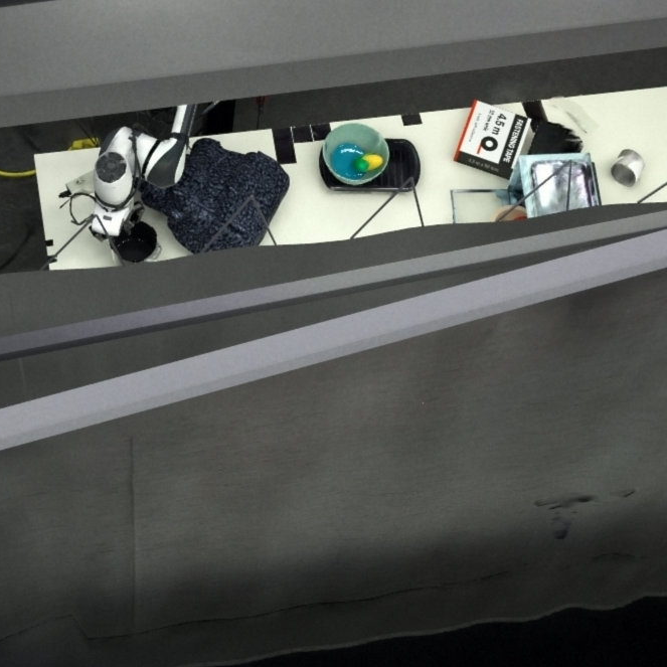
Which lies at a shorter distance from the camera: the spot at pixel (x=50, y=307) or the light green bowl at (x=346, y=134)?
spot at pixel (x=50, y=307)
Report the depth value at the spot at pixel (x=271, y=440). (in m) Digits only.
3.51
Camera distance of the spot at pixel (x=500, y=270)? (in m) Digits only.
2.99
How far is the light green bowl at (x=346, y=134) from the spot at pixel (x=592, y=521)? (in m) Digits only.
1.16
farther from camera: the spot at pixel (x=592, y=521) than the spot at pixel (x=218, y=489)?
Yes
